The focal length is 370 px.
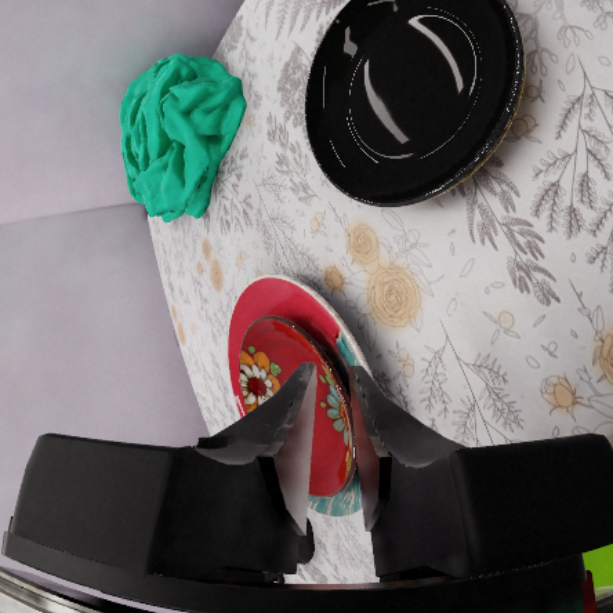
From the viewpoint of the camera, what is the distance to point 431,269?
0.671ft

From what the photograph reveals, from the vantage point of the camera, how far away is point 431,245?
20.2 cm

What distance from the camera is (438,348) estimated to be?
208 millimetres

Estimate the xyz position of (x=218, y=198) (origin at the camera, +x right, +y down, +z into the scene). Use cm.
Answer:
(-10.1, -12.4, 40.6)

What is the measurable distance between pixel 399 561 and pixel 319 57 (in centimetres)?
27.0

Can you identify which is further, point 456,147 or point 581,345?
point 456,147

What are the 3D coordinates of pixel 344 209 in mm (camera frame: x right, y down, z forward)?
(25, -68, 253)

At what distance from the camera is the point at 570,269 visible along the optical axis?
0.140 metres

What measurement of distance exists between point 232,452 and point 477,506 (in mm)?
47

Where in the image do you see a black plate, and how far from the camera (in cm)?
(432, 60), 16.3 cm

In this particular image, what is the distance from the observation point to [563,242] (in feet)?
0.461

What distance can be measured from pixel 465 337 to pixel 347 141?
14.1cm

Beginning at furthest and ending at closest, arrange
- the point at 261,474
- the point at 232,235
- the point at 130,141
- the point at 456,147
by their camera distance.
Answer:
1. the point at 130,141
2. the point at 232,235
3. the point at 456,147
4. the point at 261,474

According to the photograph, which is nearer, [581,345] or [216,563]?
[216,563]

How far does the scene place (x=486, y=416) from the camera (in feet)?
0.611

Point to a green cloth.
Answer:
(174, 173)

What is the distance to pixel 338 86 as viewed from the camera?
8.62 inches

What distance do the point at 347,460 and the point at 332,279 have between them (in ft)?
0.441

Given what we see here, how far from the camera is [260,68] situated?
30.8 centimetres
